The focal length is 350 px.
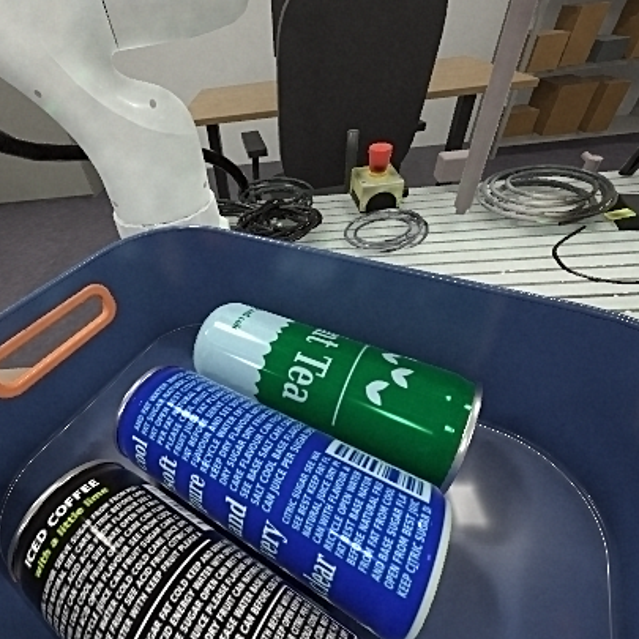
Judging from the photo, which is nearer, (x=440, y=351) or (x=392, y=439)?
(x=392, y=439)

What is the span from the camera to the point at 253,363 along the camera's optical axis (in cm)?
16.7

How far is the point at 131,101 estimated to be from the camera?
274 mm

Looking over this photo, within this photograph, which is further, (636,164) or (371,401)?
(636,164)

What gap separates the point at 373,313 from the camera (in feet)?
0.63

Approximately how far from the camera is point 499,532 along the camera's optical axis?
16.4 cm

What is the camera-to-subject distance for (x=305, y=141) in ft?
3.79

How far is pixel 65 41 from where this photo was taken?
0.23m

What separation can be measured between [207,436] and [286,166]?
121.1 cm

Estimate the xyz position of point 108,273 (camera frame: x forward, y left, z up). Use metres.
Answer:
(0.190, 0.132, 0.028)

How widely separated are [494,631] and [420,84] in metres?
1.31

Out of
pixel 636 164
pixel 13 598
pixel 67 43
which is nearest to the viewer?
pixel 13 598

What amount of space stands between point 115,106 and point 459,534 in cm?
36.9

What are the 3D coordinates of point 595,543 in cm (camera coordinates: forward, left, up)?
(16.5, -10.7, -9.2)

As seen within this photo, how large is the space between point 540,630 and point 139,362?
0.771 ft

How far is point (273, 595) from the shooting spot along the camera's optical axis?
10.0cm

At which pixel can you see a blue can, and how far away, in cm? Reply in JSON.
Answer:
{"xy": [256, 485], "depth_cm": 12.0}

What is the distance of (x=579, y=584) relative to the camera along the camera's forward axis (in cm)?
15.3
